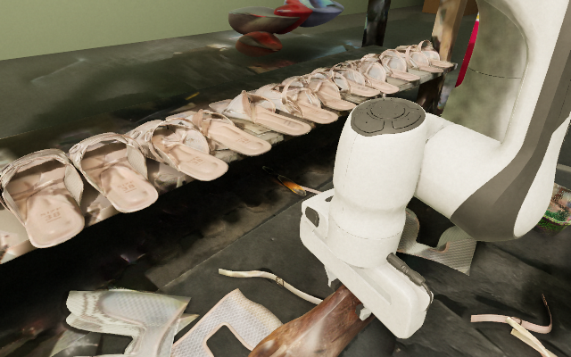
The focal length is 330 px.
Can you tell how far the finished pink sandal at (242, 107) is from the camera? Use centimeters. 71 cm.
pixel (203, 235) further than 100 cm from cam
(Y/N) N.
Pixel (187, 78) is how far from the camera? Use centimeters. 166 cm.
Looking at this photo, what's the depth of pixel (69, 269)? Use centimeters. 65 cm.
